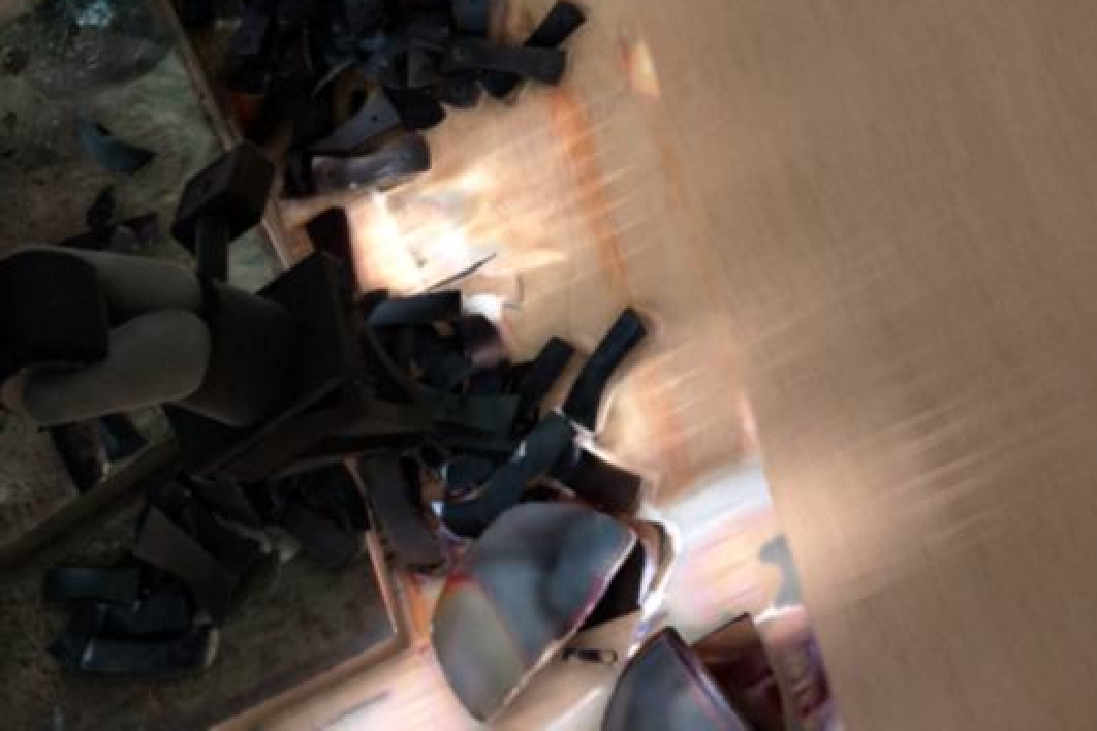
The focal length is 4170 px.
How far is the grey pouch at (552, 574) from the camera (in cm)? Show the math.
Actual span ≈ 10.7 cm
Endpoints: (438, 659), (629, 518)
Span in pixels = sqrt((629 - 438)^2 + (659 - 518)^2) = 237 px
Depth = focal length * actual span / span in pixels = 4170 * 10.7 / 237 = 188.3 cm
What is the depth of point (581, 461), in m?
1.887
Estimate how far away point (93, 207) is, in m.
2.020
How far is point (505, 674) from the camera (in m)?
1.838
